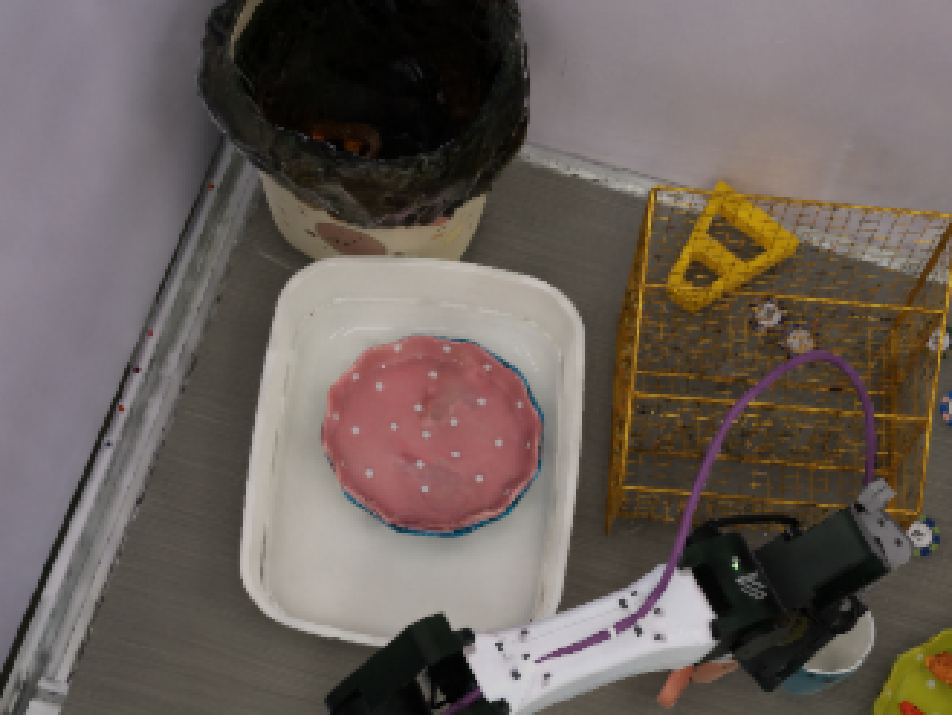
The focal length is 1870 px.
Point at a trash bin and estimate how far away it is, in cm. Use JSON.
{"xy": [328, 10], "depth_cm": 166.1}
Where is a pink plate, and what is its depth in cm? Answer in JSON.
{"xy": [409, 421], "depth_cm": 169.3}
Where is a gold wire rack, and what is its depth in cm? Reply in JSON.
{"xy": [620, 386], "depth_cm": 169.4}
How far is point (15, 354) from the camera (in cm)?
148.3
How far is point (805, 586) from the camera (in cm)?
129.9
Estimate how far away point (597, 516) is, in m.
1.70
